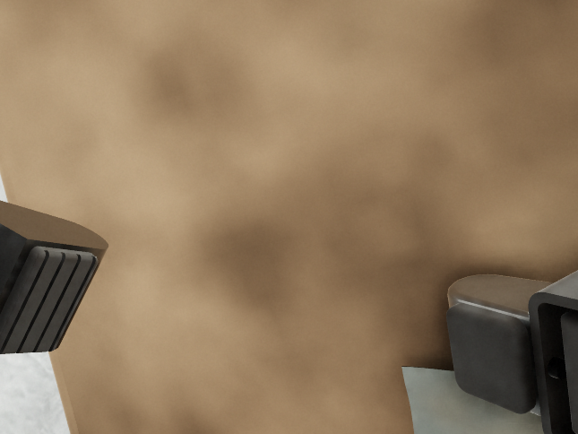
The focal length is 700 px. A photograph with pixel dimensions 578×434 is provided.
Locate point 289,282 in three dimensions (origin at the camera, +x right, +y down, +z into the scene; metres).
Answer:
(0.000, 0.016, 0.170)

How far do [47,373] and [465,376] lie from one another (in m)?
0.38

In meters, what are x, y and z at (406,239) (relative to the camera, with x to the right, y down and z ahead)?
(0.026, 0.005, 0.157)

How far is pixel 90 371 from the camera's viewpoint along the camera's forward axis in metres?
0.20

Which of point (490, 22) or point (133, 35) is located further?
point (133, 35)

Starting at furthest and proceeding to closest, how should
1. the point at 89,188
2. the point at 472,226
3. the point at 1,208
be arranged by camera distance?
the point at 89,188
the point at 472,226
the point at 1,208

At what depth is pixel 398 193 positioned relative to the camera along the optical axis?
155 millimetres

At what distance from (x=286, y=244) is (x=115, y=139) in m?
0.05

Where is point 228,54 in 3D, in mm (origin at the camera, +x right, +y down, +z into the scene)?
(-14, -38, 161)

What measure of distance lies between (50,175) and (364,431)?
0.346 feet

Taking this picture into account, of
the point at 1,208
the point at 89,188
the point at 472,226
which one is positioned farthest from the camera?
the point at 89,188

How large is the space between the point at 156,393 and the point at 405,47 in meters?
0.11

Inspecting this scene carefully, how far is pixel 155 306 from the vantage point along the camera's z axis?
0.18 meters

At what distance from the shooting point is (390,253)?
0.523 ft

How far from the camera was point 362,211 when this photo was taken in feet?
0.52

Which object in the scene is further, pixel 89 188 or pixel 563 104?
pixel 89 188

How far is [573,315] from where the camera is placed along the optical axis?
122 millimetres

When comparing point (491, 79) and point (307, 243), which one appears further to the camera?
point (307, 243)

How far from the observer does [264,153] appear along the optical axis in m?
0.16

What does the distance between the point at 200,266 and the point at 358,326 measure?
4.3 cm

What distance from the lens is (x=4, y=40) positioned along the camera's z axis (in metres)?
0.18

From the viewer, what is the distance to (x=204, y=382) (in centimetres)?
18.5

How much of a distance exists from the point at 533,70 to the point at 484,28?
0.01 meters
